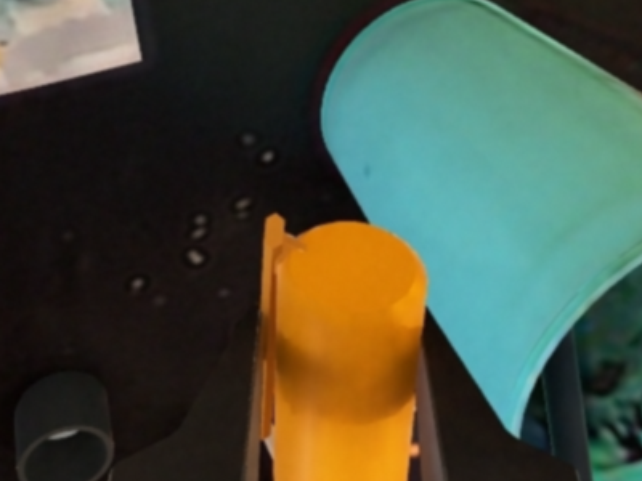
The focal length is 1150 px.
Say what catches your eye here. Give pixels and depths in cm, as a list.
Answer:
- orange marker cap (329,345): 12.3 cm
- dark grey hollow cylinder (69,457): 29.8 cm

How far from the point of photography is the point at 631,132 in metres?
0.213

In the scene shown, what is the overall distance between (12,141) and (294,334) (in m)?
0.141

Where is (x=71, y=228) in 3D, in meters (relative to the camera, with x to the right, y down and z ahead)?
(-0.058, -0.003, 0.267)

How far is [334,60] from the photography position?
0.874ft

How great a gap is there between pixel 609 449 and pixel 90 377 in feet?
0.421

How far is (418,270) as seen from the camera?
12.4 cm

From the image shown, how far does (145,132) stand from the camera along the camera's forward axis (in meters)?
0.259

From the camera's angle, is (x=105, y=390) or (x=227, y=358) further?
(x=105, y=390)

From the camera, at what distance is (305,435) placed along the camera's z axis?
0.453 ft

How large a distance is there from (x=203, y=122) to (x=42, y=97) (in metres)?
0.038

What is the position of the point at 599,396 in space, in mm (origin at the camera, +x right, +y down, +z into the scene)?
(62, 35, 257)

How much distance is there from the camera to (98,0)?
0.763 ft

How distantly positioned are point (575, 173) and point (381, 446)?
87mm

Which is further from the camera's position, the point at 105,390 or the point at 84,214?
the point at 105,390

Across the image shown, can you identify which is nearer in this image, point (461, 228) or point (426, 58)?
point (461, 228)

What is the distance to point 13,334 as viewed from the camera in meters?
0.278

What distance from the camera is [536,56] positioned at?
237 mm
